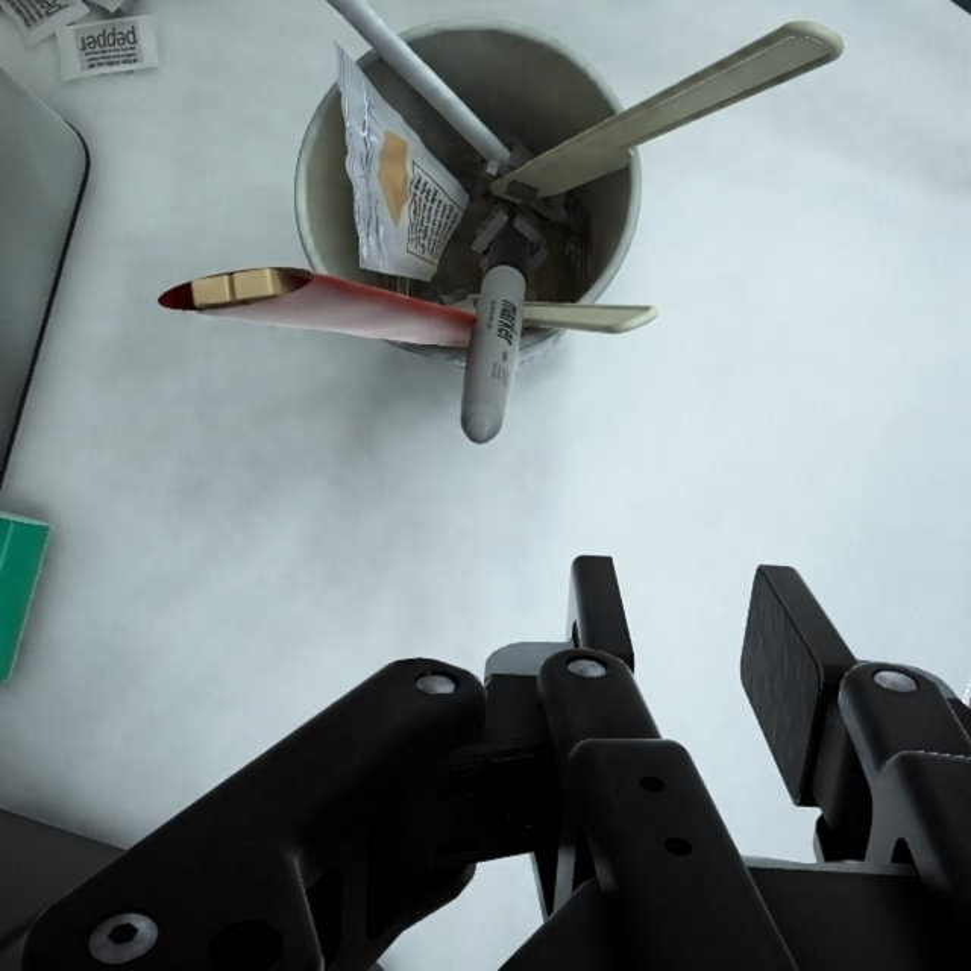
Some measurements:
- Based on the wrist camera, what up or down move of the end effector aligns it with the grey pen?
- up 2.9 cm
- Based on the wrist camera, what up or down move of the end effector aligns it with the white packet seen at column 422, row 197?
- up 5.9 cm
- Based on the wrist camera, what up or down move of the end effector aligns it with the pepper packet seen at column 114, row 46?
- up 10.8 cm
